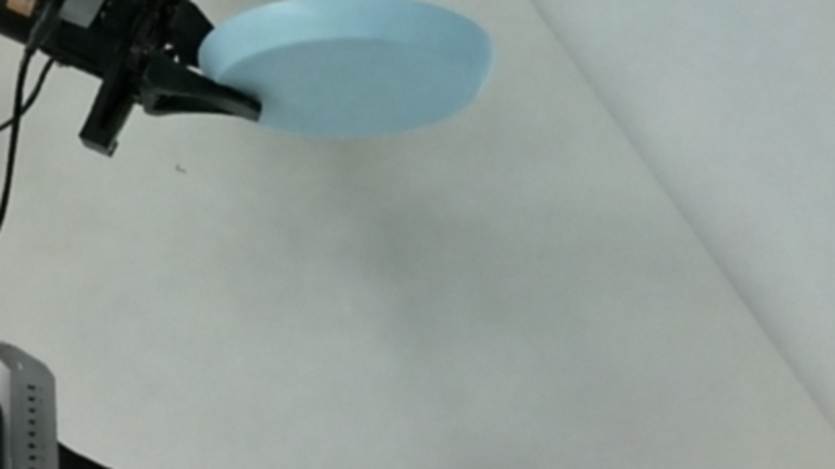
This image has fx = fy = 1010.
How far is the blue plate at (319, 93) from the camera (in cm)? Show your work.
Actual size ≈ 17.4 cm
Opposite edges: (200, 65), (493, 65)
Apparent size = 493 − 200 = 293 px
Depth = focal length × actual size / apparent size = 1010 × 17.4 / 293 = 60.0 cm
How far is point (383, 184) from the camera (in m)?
0.815
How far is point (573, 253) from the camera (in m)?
0.754
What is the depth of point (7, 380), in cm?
26.1
